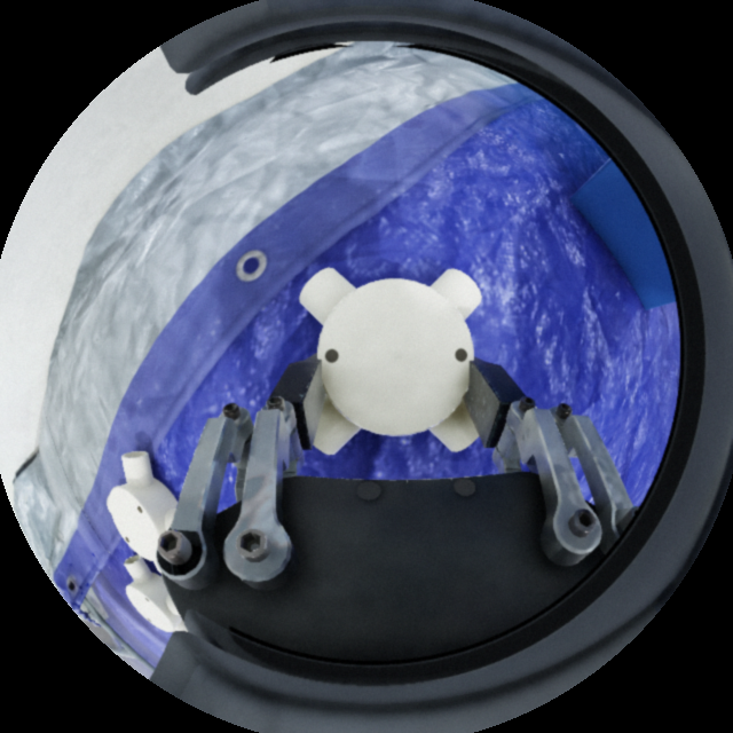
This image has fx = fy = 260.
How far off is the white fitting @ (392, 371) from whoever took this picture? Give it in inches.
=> I'd say 4.2 in.
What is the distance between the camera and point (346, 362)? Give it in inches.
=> 4.2 in.
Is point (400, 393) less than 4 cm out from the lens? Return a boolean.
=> False
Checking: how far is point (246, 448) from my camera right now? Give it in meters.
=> Somewhere near 0.068 m.
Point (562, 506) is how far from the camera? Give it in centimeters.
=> The depth is 3.2 cm.
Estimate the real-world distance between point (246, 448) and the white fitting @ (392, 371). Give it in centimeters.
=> Roughly 6.2 cm.
